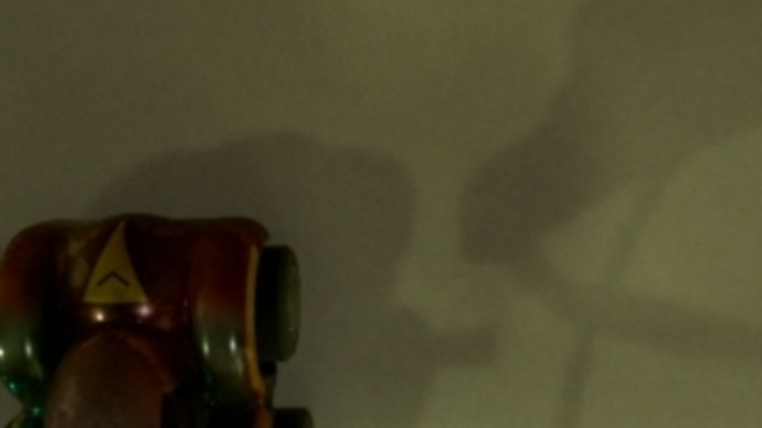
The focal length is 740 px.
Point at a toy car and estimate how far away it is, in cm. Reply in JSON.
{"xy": [109, 385], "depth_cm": 12.9}
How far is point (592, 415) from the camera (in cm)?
17.6
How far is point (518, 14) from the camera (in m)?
0.16
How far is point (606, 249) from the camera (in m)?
0.17
